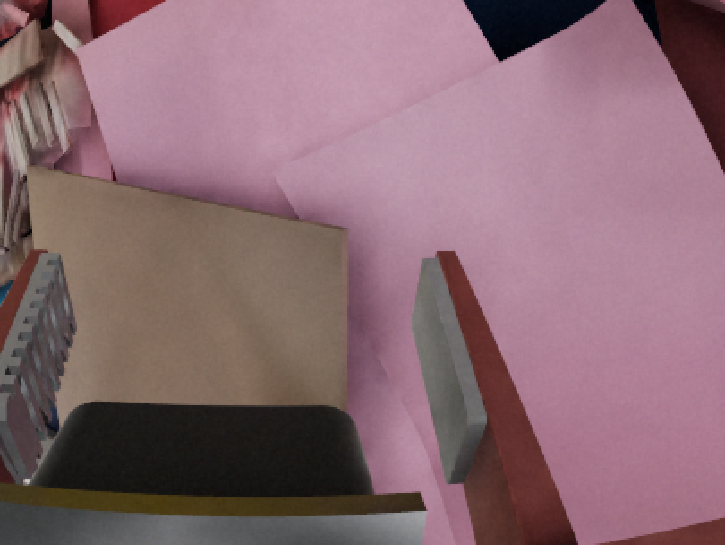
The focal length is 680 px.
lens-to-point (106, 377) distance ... 10.2 inches
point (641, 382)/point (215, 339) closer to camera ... point (641, 382)
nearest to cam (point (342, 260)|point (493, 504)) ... point (493, 504)
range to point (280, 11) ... 6.6 inches
